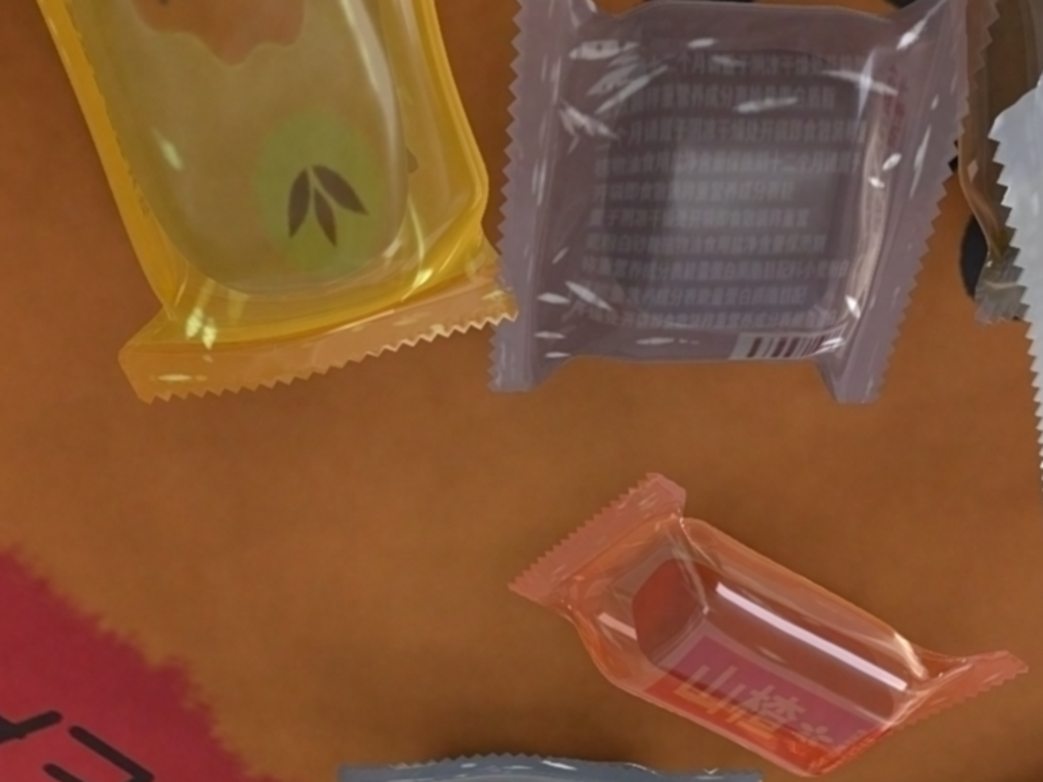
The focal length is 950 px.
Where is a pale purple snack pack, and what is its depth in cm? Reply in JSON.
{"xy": [673, 122], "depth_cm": 10.4}
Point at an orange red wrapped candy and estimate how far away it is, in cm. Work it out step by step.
Location: (660, 587)
Opposite edges: (714, 731), (795, 573)
Span in the image = √((795 - 714)² + (731 - 573)²) = 178 px
Actual span ≈ 2.9 cm
Distance = focal length × actual span / span in the image = 950 × 2.9 / 178 = 15.5 cm
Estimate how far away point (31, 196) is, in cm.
12.5
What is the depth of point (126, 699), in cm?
17.3
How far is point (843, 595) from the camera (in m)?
0.168
